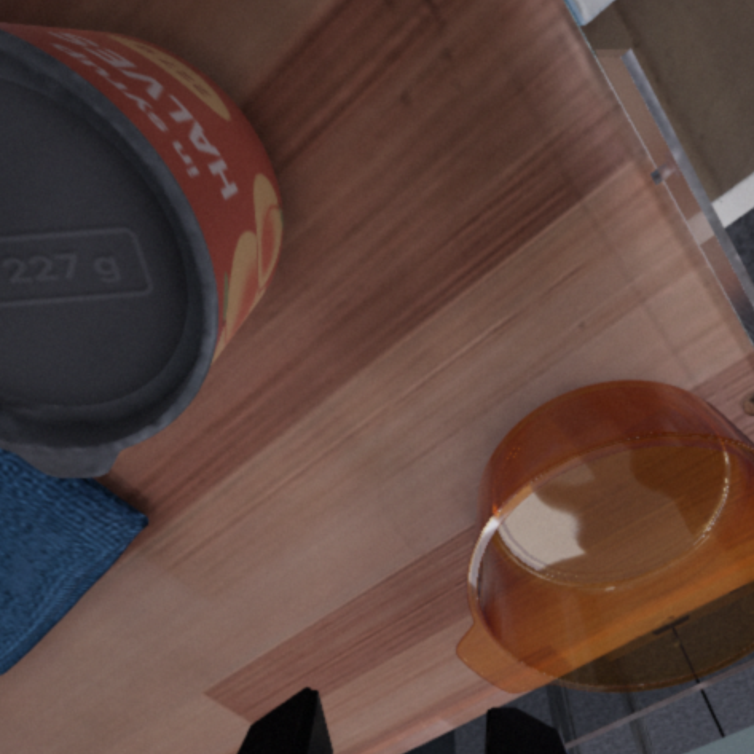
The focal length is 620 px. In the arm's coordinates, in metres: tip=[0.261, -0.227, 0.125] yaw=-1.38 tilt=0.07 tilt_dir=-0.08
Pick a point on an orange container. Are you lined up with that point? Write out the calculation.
Orange container: pixel (692, 569)
Going straight down, the gripper lands at: (416, 476)
Error right in the image ≈ 0.087 m
Error up in the image ≈ -0.031 m
Image right, in the arm's axes = (cos(yaw), sin(yaw)) = (cos(-1.38), sin(-1.38)) = (0.190, -0.982)
Image up, in the arm's axes = (-sin(yaw), cos(yaw)) = (0.982, 0.190)
Move = error right · image right + error up · image up = 0.087 · (0.190, -0.982) + (-0.031) · (0.982, 0.190) = (-0.014, -0.091) m
Goal = tip + move = (0.261, -0.227) + (-0.014, -0.091) = (0.247, -0.318) m
Length of the move = √((-0.014)² + (-0.091)²) = 0.092 m
Lined up (within 0.02 m)? 0.092 ≥ 0.02, so no
